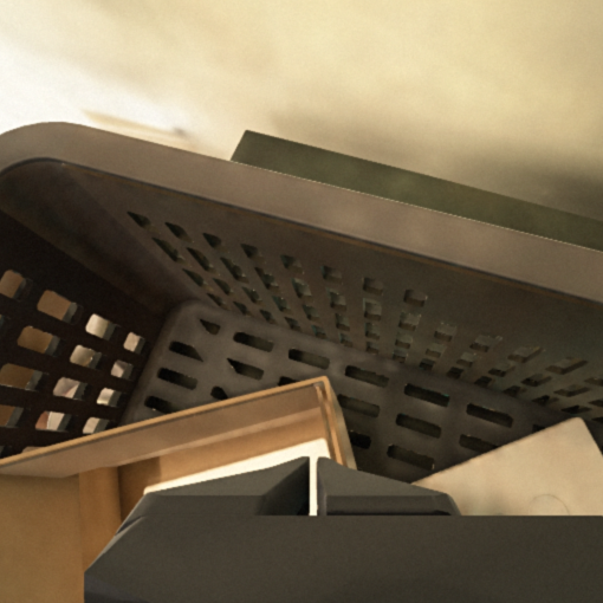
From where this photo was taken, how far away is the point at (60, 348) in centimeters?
26.2cm

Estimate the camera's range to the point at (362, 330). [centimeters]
27.1cm

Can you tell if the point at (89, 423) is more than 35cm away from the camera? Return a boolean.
true

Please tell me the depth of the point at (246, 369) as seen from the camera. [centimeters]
36.7cm

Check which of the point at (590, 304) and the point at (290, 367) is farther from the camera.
the point at (290, 367)

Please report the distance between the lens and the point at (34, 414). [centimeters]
25.6cm

